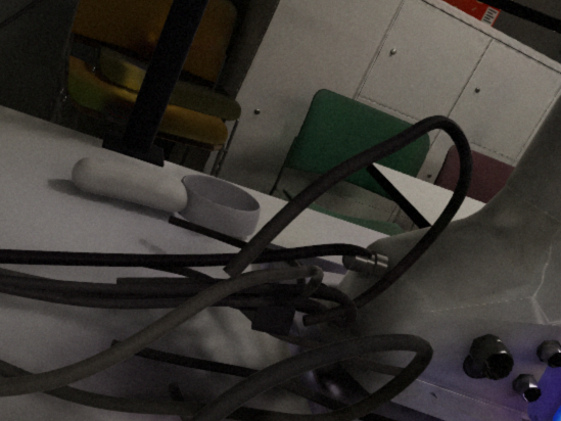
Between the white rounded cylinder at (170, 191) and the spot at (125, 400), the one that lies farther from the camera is the white rounded cylinder at (170, 191).
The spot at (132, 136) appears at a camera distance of 60.8 cm.
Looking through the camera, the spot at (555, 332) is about 37.0 cm away.
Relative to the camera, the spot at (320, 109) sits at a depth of 169.6 cm.
